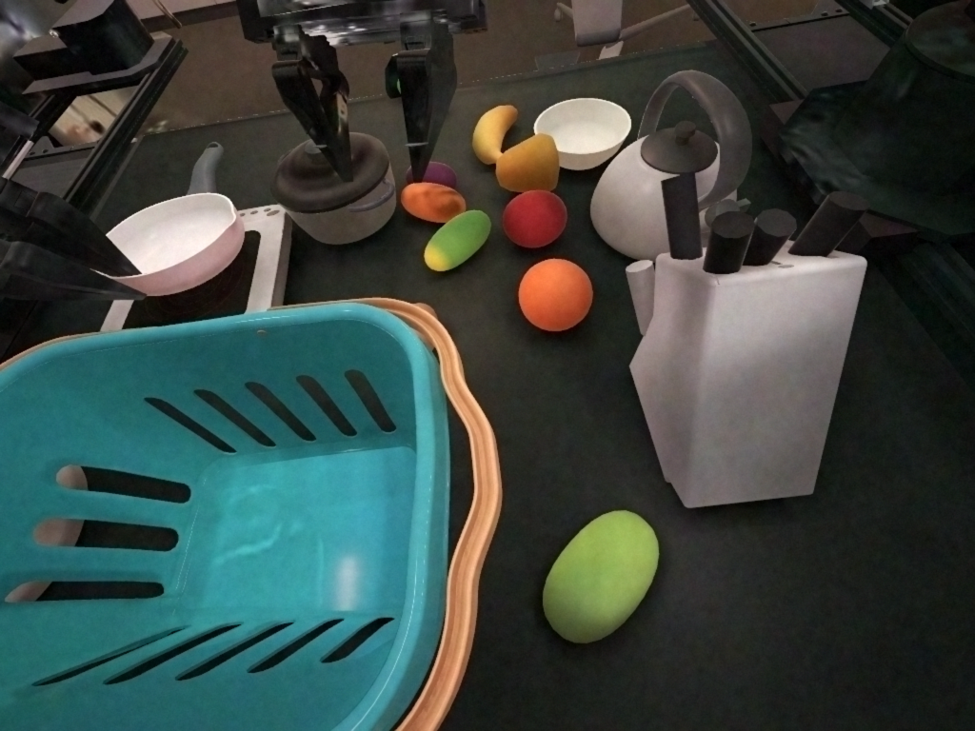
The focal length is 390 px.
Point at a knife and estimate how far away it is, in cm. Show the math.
Pixel: (825, 227)
Endpoints: (814, 215), (842, 238)
Apparent size = √((842 − 814)² + (238 − 215)²) = 36 px
Physical size ≈ 1.6 cm
Depth = focal length × physical size / apparent size = 390 × 1.6 / 36 = 17.3 cm
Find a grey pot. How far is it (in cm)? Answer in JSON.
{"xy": [357, 213], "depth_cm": 36.7}
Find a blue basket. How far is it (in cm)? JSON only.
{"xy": [300, 506], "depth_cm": 28.0}
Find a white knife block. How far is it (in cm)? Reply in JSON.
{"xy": [719, 416], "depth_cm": 20.2}
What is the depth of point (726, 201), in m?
0.287
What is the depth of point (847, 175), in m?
0.324
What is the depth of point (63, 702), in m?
0.157
